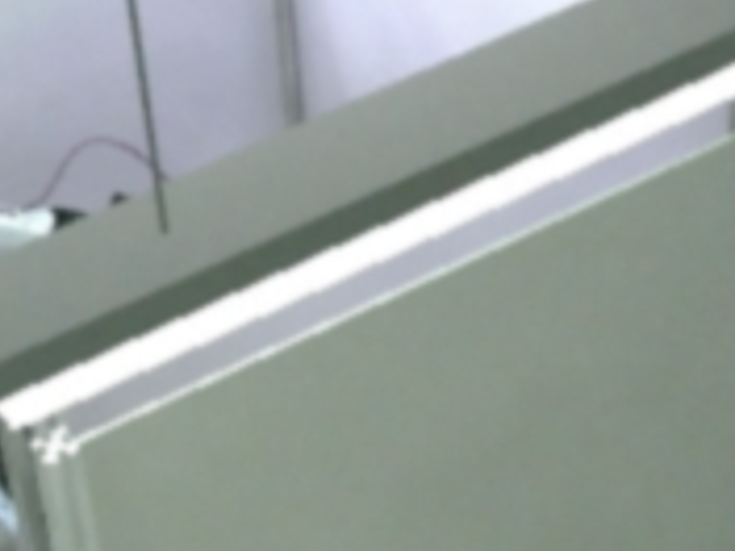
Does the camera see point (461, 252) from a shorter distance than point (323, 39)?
yes
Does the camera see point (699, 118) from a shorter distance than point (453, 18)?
yes
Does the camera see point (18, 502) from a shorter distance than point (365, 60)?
yes
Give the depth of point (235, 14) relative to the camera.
4.32 m
